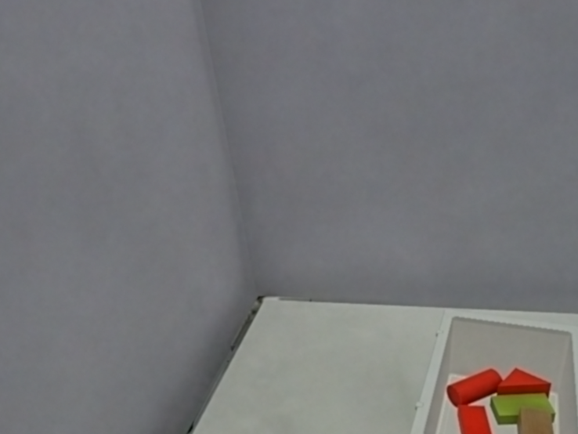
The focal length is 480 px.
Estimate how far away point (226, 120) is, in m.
0.66
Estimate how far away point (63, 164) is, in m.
0.39
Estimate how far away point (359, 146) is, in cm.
62.9
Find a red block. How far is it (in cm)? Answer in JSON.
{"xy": [464, 390], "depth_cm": 46.6}
